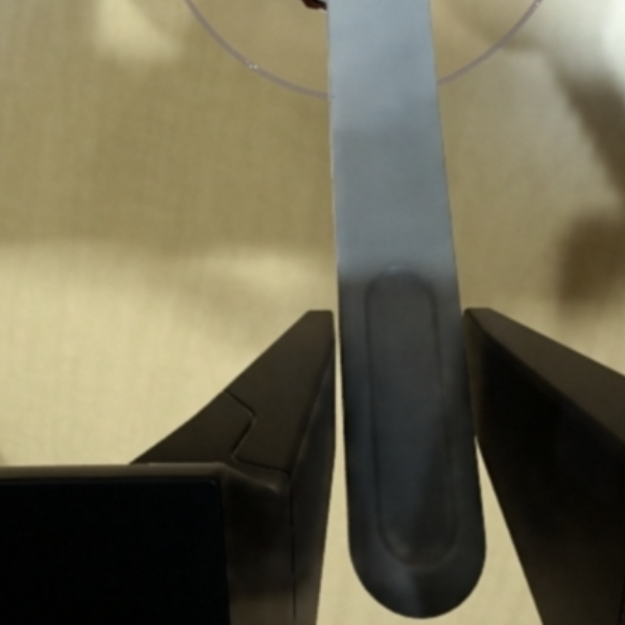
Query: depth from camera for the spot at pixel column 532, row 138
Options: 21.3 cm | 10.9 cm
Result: 21.3 cm
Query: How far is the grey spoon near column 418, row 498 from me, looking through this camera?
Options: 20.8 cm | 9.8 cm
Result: 9.8 cm
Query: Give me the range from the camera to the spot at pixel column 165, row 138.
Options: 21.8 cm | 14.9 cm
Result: 21.8 cm
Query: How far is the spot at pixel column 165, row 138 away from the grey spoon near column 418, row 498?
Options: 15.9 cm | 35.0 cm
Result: 15.9 cm
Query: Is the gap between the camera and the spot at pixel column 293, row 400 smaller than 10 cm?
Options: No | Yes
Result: Yes
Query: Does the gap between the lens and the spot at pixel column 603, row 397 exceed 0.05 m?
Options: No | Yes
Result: Yes
